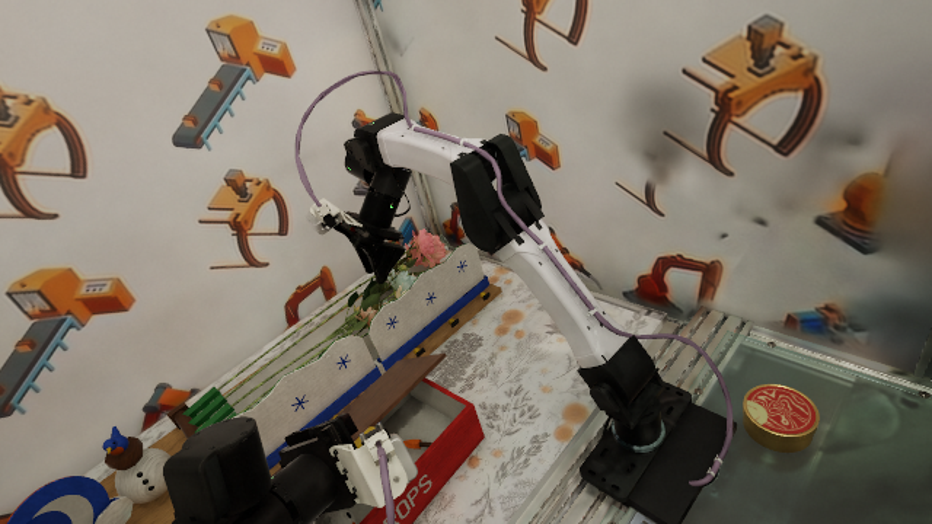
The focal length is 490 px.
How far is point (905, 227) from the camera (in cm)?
61.3
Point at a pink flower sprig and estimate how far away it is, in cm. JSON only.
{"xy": [424, 243], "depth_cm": 109.2}
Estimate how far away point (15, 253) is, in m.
0.785
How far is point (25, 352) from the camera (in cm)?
82.3
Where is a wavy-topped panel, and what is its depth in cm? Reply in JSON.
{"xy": [407, 325], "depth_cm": 93.9}
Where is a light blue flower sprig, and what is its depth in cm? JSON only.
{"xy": [409, 281], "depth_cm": 100.0}
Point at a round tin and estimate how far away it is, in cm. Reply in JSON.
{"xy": [763, 414], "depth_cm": 65.2}
